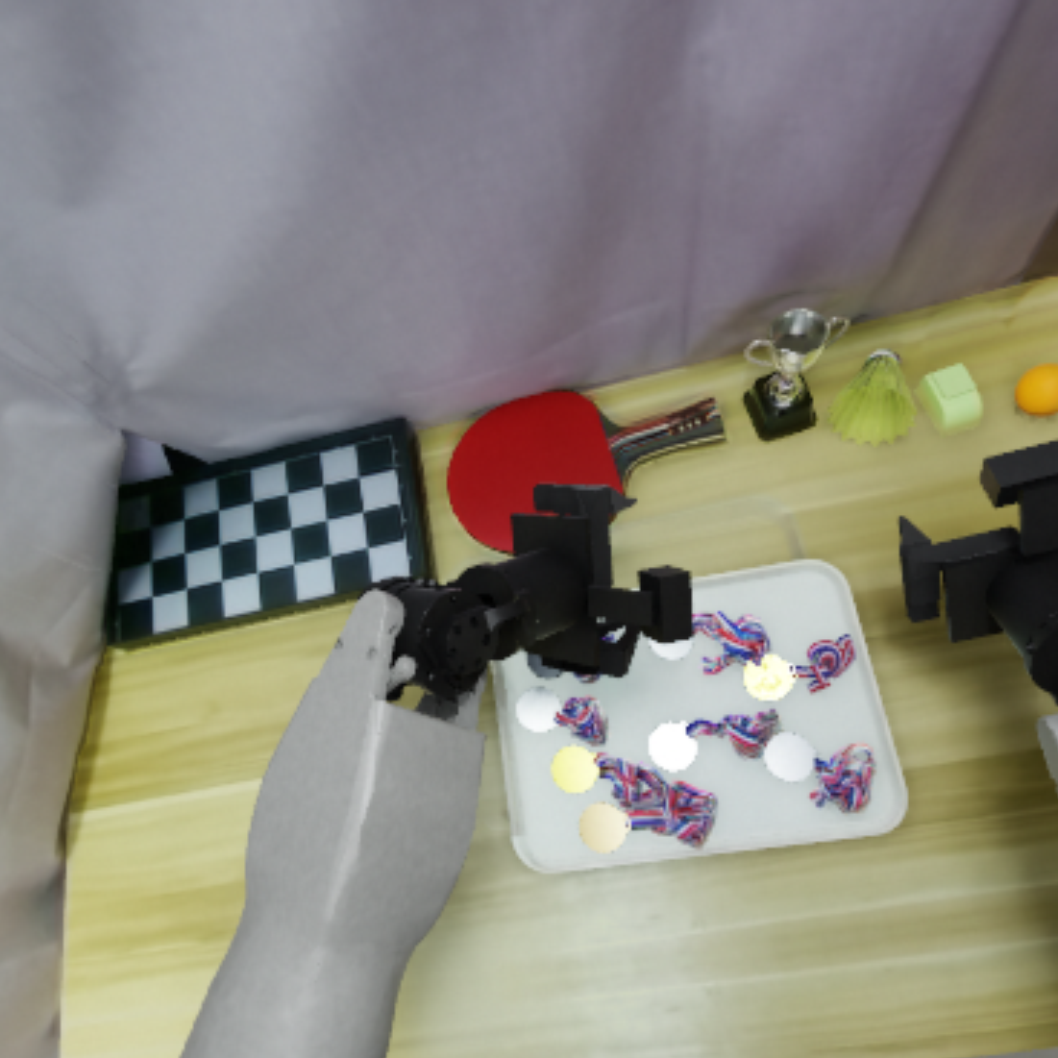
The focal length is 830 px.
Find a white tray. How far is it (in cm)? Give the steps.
Location: (543, 808)
Edges: (498, 739), (879, 692)
Apparent span = sqrt((879 - 498)^2 + (739 - 692)^2) = 384 px
Real span ≈ 32.0 cm
Distance from the camera = focal length * real span / apparent span = 830 * 32.0 / 384 = 69.2 cm
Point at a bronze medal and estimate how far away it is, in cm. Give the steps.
Location: (606, 823)
Edges: (579, 819), (717, 814)
Apparent span = sqrt((717 - 579)^2 + (819 - 814)^2) = 138 px
Real span ≈ 11.2 cm
Distance from the camera = focal length * real span / apparent span = 830 * 11.2 / 138 = 67.4 cm
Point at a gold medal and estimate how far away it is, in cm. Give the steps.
Location: (629, 797)
Edges: (550, 764), (665, 793)
Apparent span = sqrt((665 - 550)^2 + (793 - 764)^2) = 119 px
Real span ≈ 9.8 cm
Distance from the camera = focal length * real span / apparent span = 830 * 9.8 / 119 = 68.4 cm
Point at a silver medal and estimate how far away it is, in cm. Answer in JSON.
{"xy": [854, 785], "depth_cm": 64.1}
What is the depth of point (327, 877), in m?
0.403
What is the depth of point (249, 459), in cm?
84.0
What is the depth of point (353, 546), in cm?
78.4
